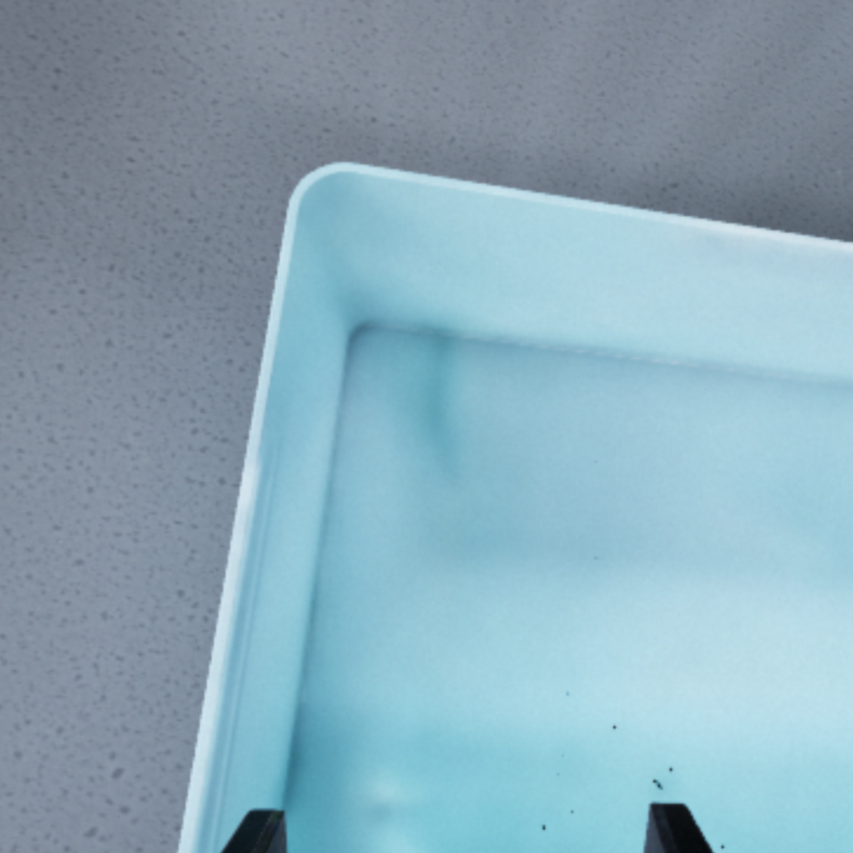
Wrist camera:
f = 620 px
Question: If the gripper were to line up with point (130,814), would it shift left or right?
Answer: Left.

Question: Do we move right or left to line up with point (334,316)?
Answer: Left.

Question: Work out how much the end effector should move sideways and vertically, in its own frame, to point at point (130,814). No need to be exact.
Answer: Left by 12 cm, down by 10 cm.

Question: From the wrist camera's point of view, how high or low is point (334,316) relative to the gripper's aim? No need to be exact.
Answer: Up by 7 cm.

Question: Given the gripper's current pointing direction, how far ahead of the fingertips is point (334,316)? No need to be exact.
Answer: Approximately 14 cm.

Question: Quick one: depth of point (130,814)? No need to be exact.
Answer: Approximately 22 cm.

